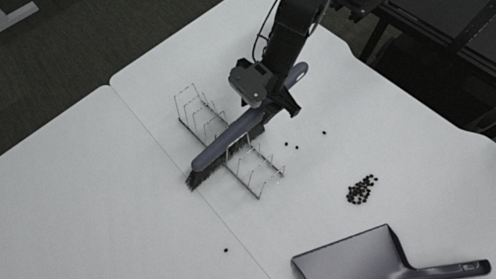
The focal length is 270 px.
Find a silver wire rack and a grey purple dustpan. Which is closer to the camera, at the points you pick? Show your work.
Silver wire rack: pixel (249, 189), depth ~ 61.3 cm
Grey purple dustpan: pixel (360, 272), depth ~ 53.7 cm
Compare the depths: 53.7 < 61.3
Closer: grey purple dustpan
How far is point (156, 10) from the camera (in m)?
1.965
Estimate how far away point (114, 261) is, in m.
0.587
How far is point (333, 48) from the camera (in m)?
0.769
